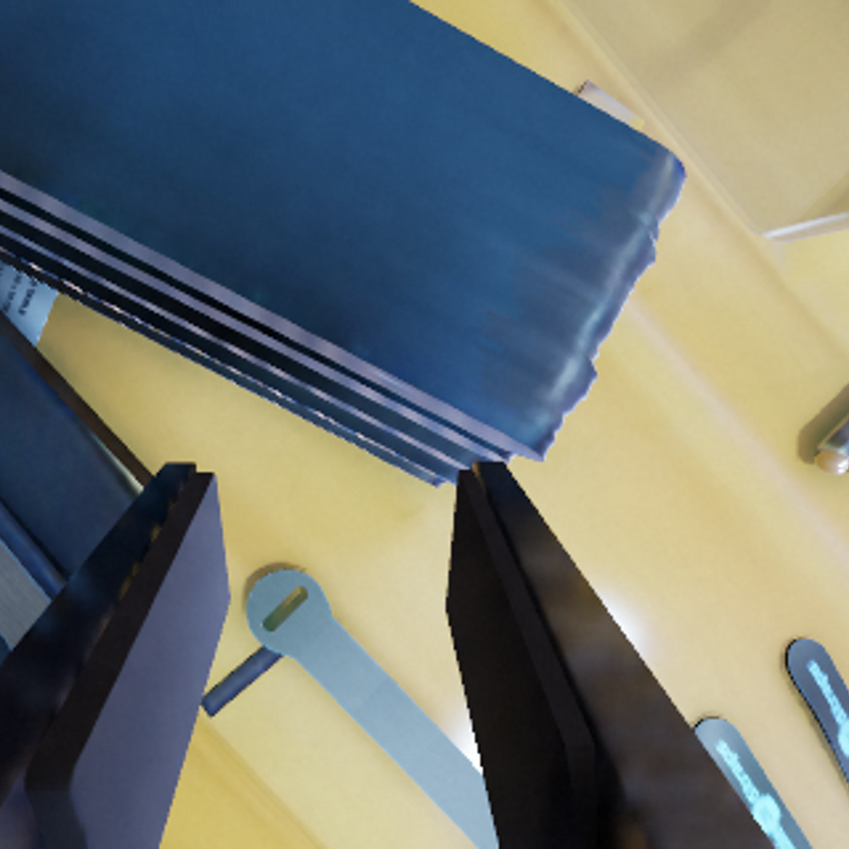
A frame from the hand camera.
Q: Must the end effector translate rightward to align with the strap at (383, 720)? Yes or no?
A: yes
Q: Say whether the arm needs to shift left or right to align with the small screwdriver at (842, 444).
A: right
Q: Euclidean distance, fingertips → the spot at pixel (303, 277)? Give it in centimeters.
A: 5.1 cm
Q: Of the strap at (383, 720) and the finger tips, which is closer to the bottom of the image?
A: the strap at (383, 720)
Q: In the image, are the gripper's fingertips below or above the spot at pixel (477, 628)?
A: above
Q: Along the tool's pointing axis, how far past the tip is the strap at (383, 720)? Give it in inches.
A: 2.7 in
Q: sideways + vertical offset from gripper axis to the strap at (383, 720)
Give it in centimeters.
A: right: 1.4 cm, then down: 13.0 cm
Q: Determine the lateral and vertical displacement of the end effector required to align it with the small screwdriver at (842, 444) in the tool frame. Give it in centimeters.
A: right: 18.7 cm, then down: 4.2 cm
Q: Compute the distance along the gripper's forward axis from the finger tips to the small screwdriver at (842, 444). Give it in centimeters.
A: 11.5 cm
